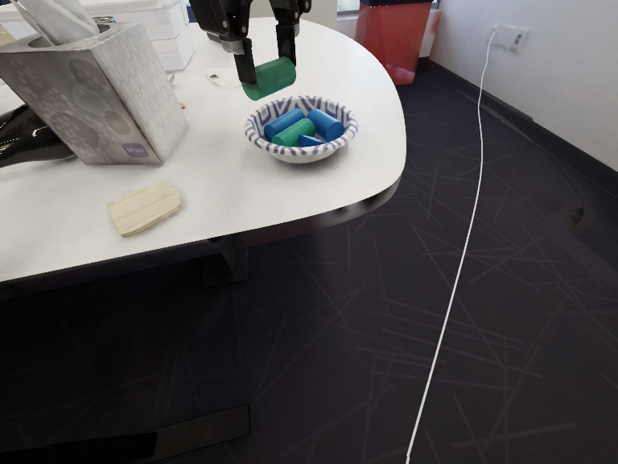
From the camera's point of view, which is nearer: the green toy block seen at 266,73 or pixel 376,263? The green toy block seen at 266,73
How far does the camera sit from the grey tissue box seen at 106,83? Around 23.9 cm
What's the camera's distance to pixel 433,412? Around 72.6 cm
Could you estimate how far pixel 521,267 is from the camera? Around 102.2 cm
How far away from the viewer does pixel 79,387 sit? Around 80.2 cm
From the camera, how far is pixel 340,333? Around 88.1 cm
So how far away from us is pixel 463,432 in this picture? Around 69.4 cm
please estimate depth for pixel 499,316 Around 89.7 cm
